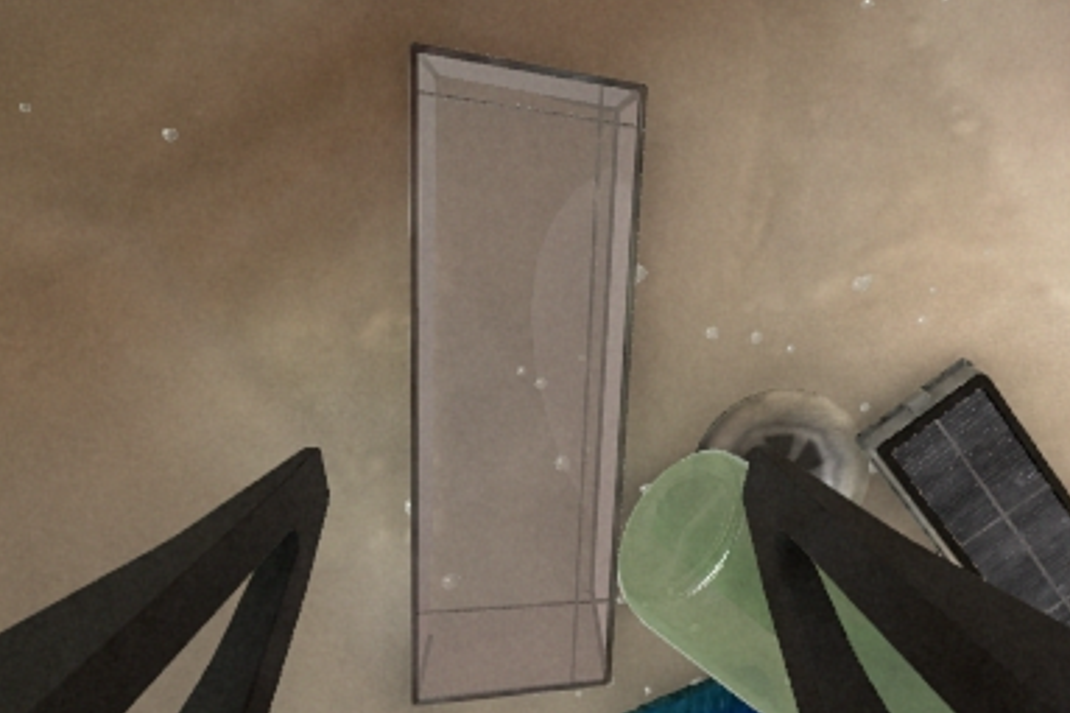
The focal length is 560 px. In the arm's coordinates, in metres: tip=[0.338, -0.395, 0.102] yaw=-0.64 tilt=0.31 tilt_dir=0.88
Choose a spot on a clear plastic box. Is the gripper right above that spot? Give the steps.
Clear plastic box: pixel (484, 599)
Spot straight below the gripper: (532, 386)
Gap right in the picture ≈ -0.013 m
Gap up in the picture ≈ -0.067 m
Picture right, in the arm's axes = (cos(yaw), sin(yaw)) = (cos(-0.64), sin(-0.64)) = (0.802, -0.597)
Picture up, in the arm's axes = (-sin(yaw), cos(yaw)) = (0.597, 0.802)
Move = gap right * picture right + gap up * picture up = -0.013 * (0.802, -0.597) + (-0.067) * (0.597, 0.802) = (-0.050, -0.046) m
Target = tip + move = (0.338, -0.395) + (-0.050, -0.046) = (0.288, -0.441) m
Length of the move = sqrt((-0.050)^2 + (-0.046)^2) = 0.068 m
Lined up (within 0.02 m)? 0.068 >= 0.02, so no
